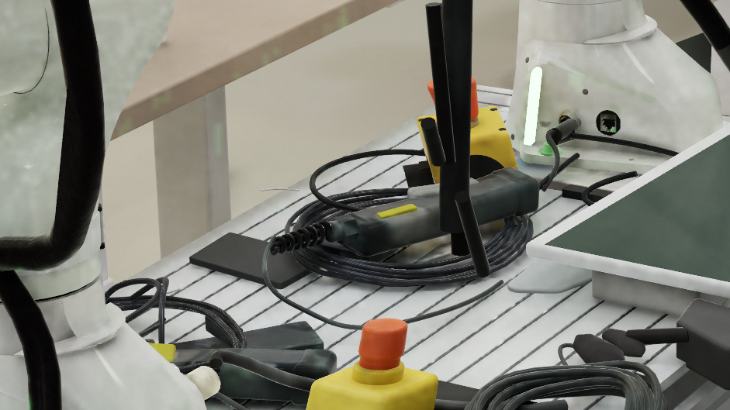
What is the distance between the camera and the dark grey handheld controller at <368, 229>?
The dark grey handheld controller at <368, 229> sits about 2.51 meters away.

What is the distance between the camera and point <639, 129>?
Point <639, 129> sits about 2.71 meters away.

What is the distance between the camera and point <529, 397>?
Point <529, 397> sits about 2.22 meters away.

What is the distance between the camera and point <267, 11>?
Point <267, 11> sits about 2.77 meters away.

What is the distance between the camera and point <147, 12>?
Point <147, 12> sits about 2.06 meters away.

